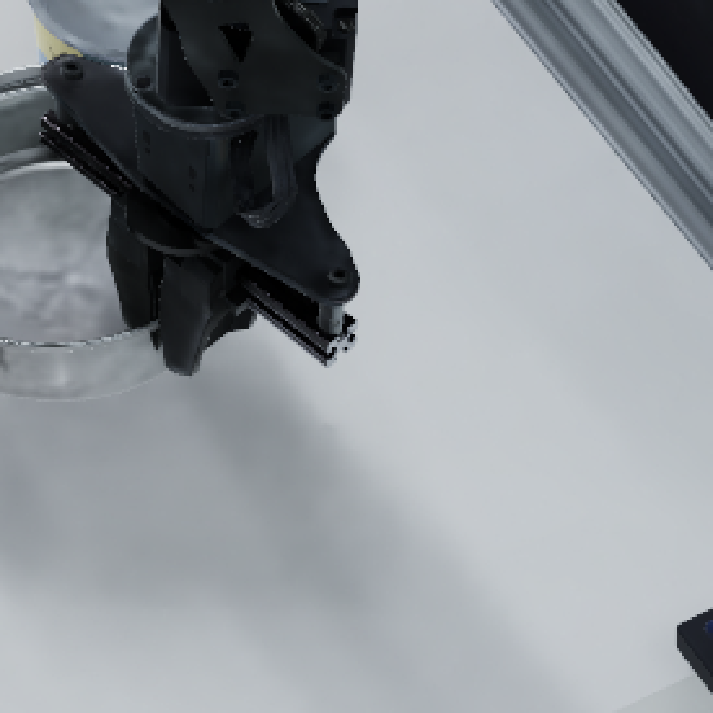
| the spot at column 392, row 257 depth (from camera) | 1.62 m |
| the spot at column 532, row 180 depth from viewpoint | 1.64 m |
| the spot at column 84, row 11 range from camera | 1.62 m |
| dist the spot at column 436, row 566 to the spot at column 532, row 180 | 0.14 m |
